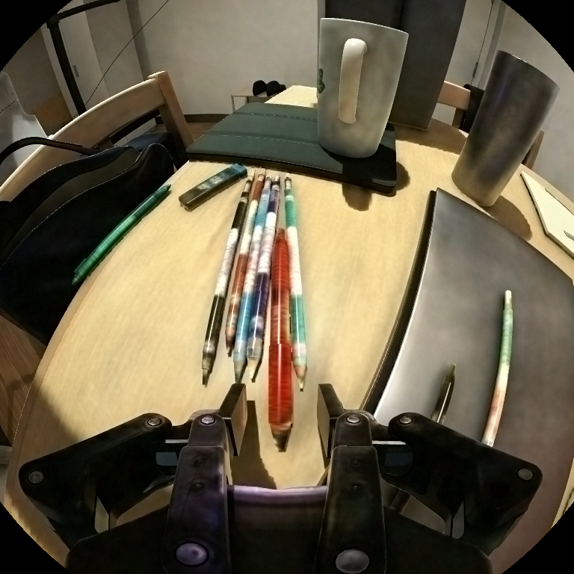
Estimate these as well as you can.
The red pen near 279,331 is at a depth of 14.5 centimeters.
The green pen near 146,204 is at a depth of 21.1 centimeters.
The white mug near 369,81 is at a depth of 15.8 centimeters.
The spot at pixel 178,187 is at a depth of 23.6 centimeters.
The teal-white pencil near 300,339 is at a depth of 14.6 centimeters.
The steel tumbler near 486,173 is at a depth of 19.9 centimeters.
